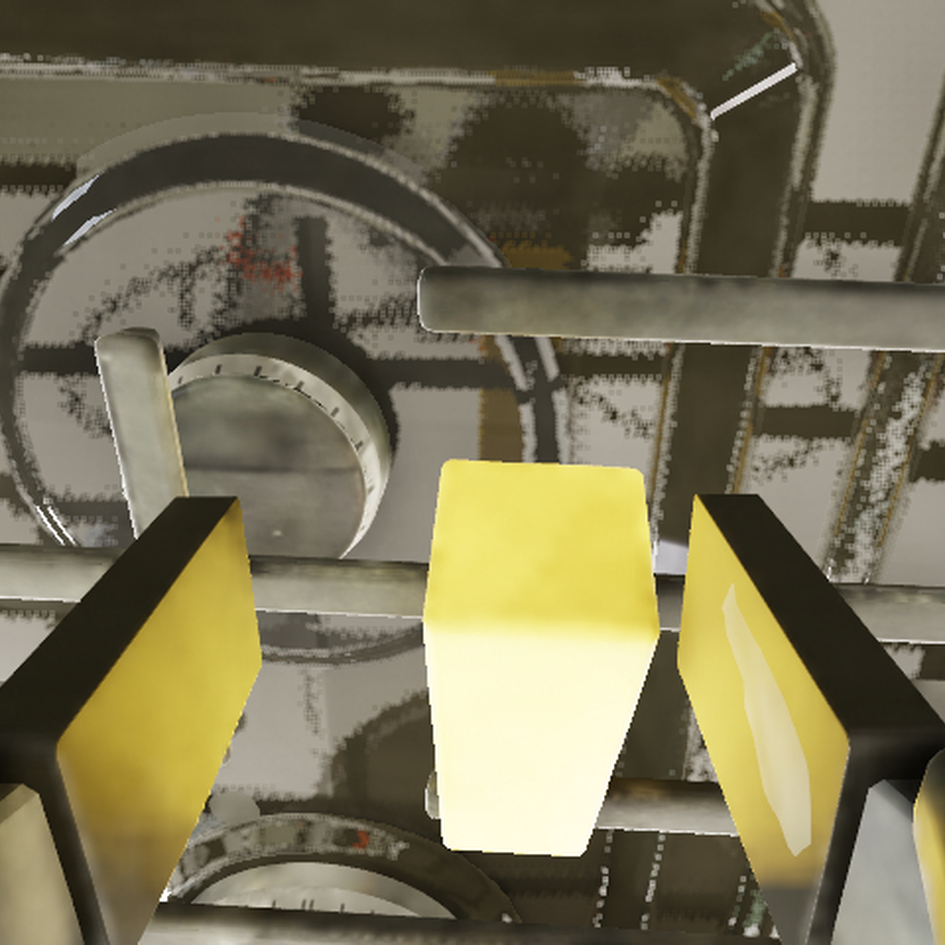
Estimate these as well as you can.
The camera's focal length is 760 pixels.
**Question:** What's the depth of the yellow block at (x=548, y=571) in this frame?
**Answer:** Approximately 8.9cm

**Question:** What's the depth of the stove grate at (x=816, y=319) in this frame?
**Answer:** Approximately 10.4cm

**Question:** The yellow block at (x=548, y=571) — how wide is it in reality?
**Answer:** Approximately 2.6cm

